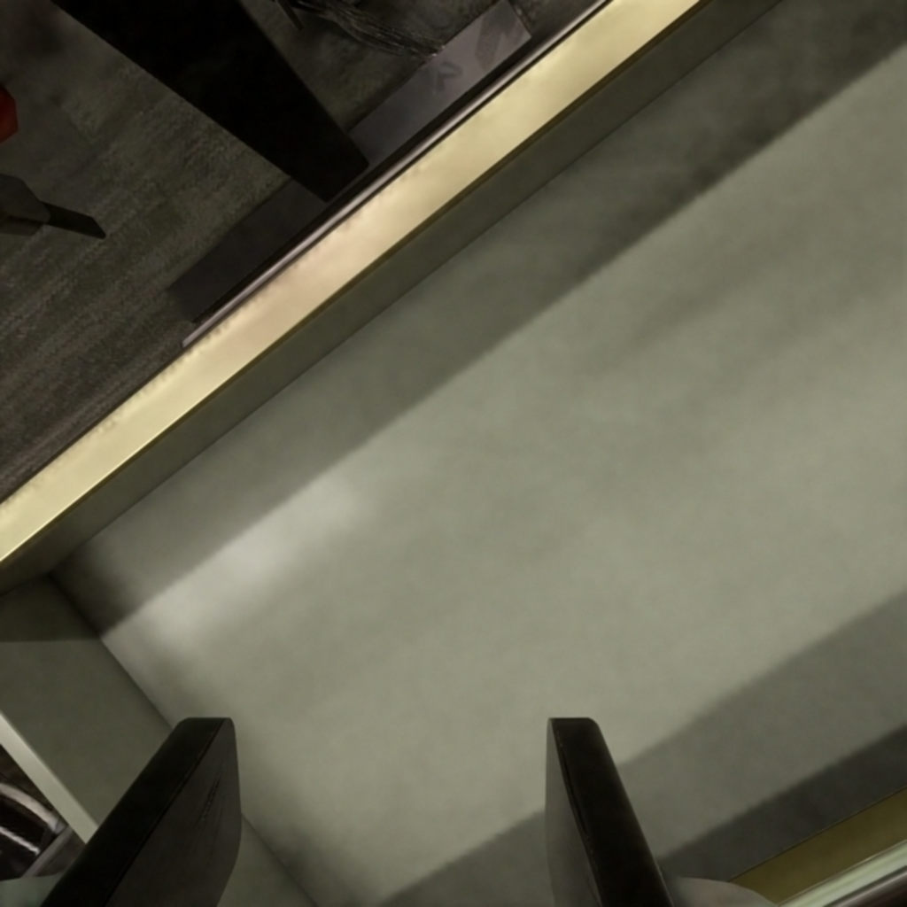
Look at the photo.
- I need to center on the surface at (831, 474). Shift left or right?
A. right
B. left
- A
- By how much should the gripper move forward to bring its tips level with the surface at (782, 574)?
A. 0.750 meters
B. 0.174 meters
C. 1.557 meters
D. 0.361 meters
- B
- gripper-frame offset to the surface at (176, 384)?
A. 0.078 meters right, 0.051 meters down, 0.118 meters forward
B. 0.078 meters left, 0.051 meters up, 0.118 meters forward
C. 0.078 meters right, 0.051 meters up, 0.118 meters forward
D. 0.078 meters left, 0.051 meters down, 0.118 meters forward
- B
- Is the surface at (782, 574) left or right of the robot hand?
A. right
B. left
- A
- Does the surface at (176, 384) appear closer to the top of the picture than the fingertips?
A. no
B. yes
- B
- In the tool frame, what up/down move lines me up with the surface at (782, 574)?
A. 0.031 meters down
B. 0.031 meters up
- A
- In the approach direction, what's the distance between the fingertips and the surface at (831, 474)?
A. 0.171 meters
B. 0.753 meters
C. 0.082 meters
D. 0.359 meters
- A
